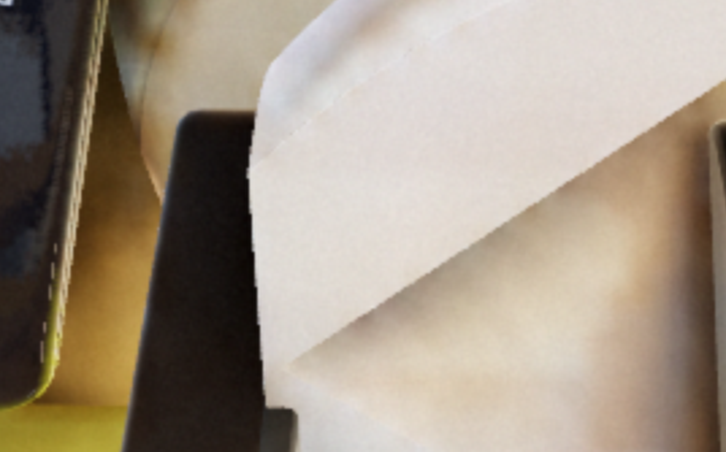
Comparing point (247, 28) with point (559, 261), the nearer to the camera is point (559, 261).
The actual distance between point (247, 28) and point (559, 261) is close to 2 in.
Relative to the camera, point (686, 299) sits at a depth of 3 in.
The segment joining point (453, 171) and point (234, 115) has a length of 1 in.
